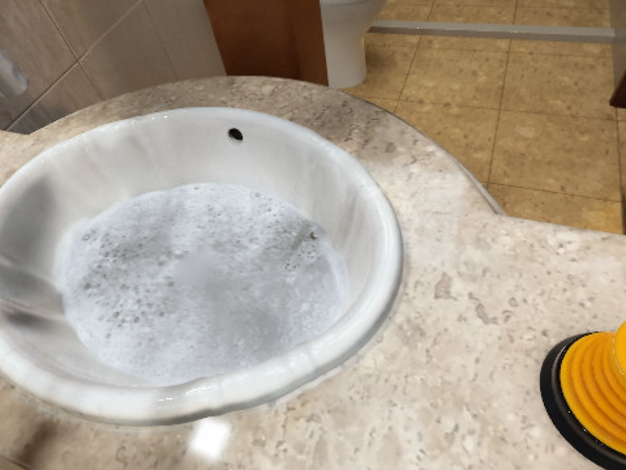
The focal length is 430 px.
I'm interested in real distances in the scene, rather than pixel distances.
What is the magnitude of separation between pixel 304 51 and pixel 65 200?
0.419 m

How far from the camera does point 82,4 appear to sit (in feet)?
3.677

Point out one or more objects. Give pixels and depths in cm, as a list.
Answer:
- white oval sink [33,217]: 51.9 cm

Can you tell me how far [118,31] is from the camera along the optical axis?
1248mm

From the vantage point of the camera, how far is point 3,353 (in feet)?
1.200

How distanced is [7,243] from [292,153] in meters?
0.347

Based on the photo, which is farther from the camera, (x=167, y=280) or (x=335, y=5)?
(x=335, y=5)

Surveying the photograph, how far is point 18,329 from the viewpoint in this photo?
0.406 meters

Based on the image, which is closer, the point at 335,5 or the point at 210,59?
the point at 335,5

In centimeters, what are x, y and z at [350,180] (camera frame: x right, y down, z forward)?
(3.7, -5.6, 44.0)

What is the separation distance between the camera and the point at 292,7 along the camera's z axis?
607mm

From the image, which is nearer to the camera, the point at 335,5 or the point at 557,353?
the point at 557,353

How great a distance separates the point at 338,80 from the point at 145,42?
0.804m

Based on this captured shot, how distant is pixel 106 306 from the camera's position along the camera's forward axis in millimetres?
496

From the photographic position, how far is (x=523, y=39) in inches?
74.51

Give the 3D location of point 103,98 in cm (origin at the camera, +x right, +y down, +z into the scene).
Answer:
(-62.6, -40.6, 124.6)

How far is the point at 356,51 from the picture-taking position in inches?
68.87

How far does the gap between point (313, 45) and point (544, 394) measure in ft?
2.001
